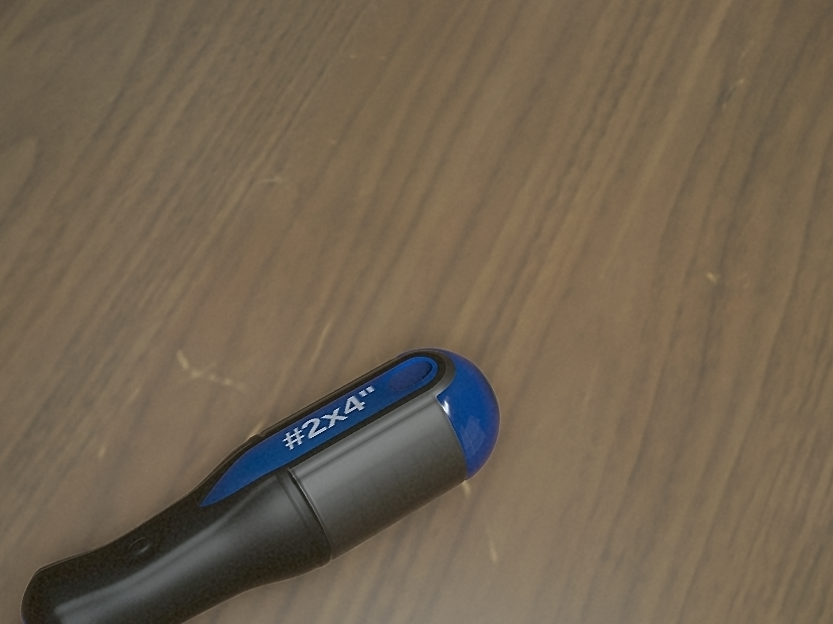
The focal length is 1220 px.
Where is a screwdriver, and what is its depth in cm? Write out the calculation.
Position in the image: (441, 411)
Edge pixels: (221, 461), (290, 577)
Span in the image = √((290 − 221)² + (577 − 461)²) = 135 px
True span ≈ 3.0 cm
Depth = focal length × true span / span in the image = 1220 × 3.0 / 135 = 27.1 cm
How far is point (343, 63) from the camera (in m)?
0.350
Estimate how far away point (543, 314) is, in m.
0.326
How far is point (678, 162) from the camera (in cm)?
35.4
